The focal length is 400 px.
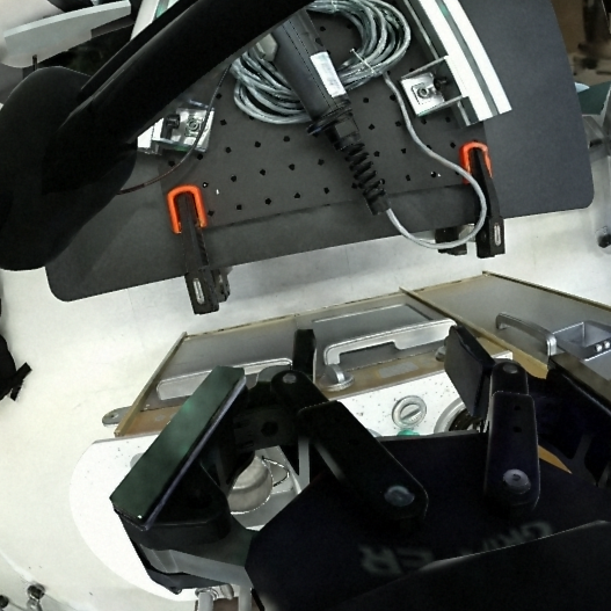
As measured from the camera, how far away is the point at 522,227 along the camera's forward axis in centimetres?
110.7

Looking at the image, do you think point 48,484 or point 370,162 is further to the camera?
point 48,484

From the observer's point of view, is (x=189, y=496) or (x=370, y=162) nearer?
(x=189, y=496)

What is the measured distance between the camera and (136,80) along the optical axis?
22 mm

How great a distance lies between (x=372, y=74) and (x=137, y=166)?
0.733 feet

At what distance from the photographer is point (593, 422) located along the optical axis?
94 mm

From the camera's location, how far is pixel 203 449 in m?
0.090

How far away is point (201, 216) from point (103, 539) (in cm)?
60.9

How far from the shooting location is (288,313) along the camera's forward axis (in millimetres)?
1095

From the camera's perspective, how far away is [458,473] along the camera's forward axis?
81mm

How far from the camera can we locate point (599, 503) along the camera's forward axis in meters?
0.064

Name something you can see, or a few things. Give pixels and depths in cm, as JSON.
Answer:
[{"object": "black cylinder", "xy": [334, 108], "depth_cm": 28.2}, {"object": "grey cable", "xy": [351, 68], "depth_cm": 29.2}]

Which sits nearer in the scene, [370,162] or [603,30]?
[370,162]

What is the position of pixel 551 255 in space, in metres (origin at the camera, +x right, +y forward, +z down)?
(0.799, 1.136, -0.160)

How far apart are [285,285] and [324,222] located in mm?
728

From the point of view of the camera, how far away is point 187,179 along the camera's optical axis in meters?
0.322

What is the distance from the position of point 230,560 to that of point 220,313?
103.2 cm

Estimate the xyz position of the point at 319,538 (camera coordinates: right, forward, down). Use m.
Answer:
(0.002, 0.068, 0.044)
